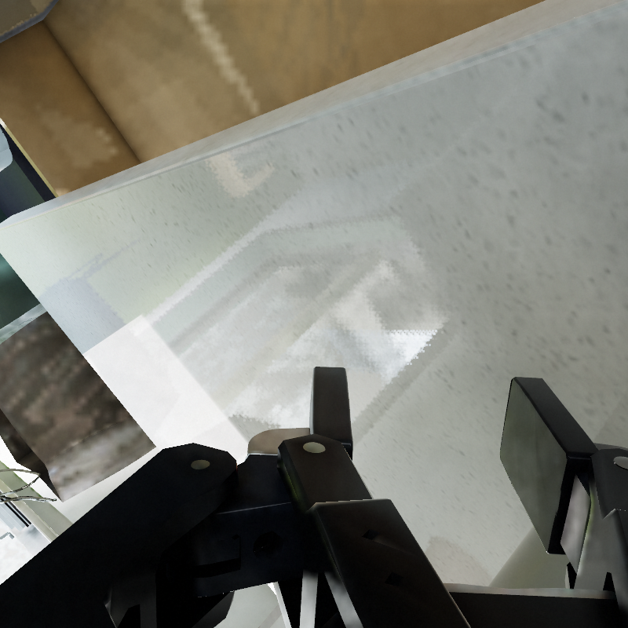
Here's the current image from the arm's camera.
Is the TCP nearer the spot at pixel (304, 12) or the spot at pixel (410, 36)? the spot at pixel (410, 36)
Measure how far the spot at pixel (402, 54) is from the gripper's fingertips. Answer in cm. about 34.9 centimeters
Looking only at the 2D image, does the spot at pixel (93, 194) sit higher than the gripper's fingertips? yes
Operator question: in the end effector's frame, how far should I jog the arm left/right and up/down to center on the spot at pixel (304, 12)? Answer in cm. left 2.7 centimeters, up 11.3 centimeters
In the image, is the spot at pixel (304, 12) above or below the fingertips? above
